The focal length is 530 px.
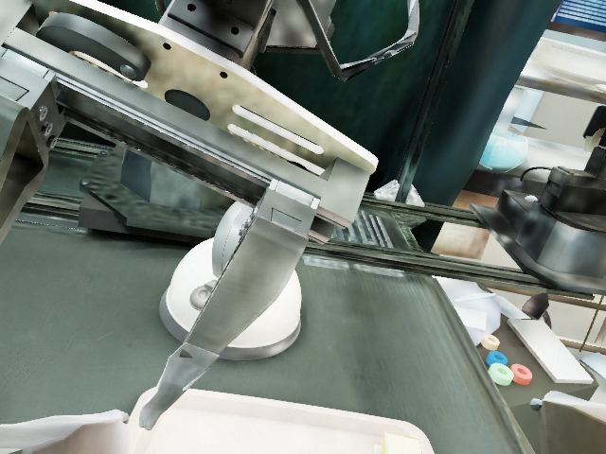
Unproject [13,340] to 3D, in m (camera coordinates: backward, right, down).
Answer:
(-0.410, -0.224, 0.088)

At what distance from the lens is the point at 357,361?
1.579 ft

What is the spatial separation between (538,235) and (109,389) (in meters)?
0.564

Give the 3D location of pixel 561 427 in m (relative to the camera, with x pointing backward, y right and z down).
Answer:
(-0.076, 0.037, 0.029)

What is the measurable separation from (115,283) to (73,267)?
0.152ft

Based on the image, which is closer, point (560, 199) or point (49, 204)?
point (49, 204)

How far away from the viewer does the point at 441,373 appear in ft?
1.622

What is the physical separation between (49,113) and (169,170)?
36.7 centimetres

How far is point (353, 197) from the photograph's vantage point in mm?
200

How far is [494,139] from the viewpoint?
1.113 meters

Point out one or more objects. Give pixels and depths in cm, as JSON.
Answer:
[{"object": "green toy ring", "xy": [506, 375], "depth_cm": 84.8}]

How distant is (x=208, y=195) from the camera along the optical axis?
0.578m

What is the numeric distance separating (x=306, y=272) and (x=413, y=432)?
23.5 cm

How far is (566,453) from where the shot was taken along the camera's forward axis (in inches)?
2.96

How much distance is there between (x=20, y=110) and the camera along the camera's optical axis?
0.162 metres

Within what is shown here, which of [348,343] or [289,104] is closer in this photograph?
[289,104]

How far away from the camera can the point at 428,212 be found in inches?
32.42

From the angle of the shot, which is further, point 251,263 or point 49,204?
point 49,204
